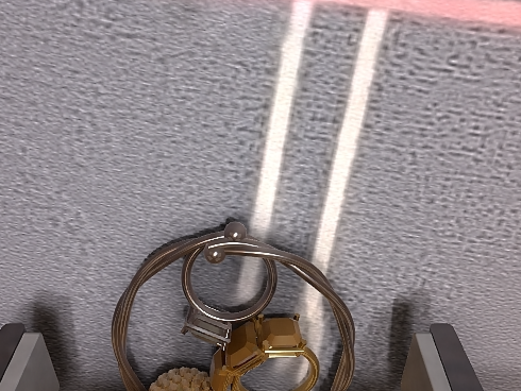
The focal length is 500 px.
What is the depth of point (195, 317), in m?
0.10
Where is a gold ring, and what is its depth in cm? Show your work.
Pixel: (285, 330)
Endpoints: (211, 362), (317, 359)
Size in pixels = √((317 − 211)² + (362 − 359)²) = 106 px
True size ≈ 2.3 cm
Depth = focal length × true size / size in pixels = 500 × 2.3 / 106 = 10.8 cm
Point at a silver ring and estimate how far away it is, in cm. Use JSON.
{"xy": [217, 325], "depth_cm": 10.2}
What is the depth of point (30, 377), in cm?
9.0
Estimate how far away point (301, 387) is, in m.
0.12
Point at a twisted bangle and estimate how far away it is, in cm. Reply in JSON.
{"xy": [232, 242], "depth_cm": 9.6}
